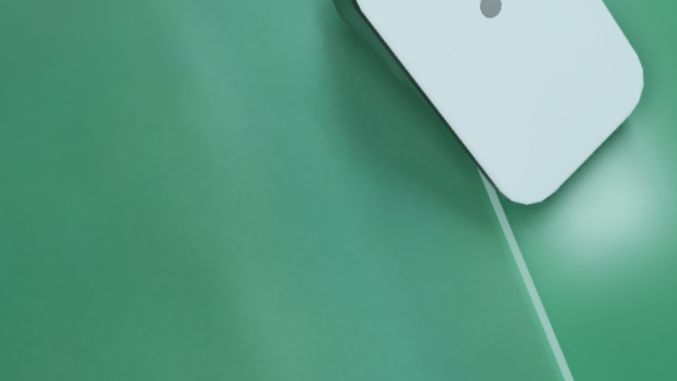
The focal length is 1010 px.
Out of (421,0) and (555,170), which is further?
(555,170)

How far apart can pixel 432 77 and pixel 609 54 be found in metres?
0.044

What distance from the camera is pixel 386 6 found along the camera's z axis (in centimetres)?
19.8

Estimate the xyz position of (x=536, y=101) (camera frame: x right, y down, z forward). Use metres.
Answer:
(0.043, -0.019, 0.215)

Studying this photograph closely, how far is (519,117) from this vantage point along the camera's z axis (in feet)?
0.704

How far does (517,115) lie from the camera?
21.4 cm

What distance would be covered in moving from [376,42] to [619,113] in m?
0.057

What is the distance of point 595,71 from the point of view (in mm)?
219

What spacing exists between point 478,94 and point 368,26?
1.06 inches

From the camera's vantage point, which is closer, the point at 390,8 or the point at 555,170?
the point at 390,8

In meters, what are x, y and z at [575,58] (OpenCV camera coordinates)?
(0.051, -0.029, 0.217)

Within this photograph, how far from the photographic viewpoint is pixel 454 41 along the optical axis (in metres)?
0.205

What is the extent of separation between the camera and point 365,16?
0.200 metres

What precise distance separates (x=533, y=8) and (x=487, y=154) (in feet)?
0.105

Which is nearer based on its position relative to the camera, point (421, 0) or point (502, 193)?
point (421, 0)

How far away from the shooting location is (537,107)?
0.216m

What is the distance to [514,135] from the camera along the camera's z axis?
21.5cm
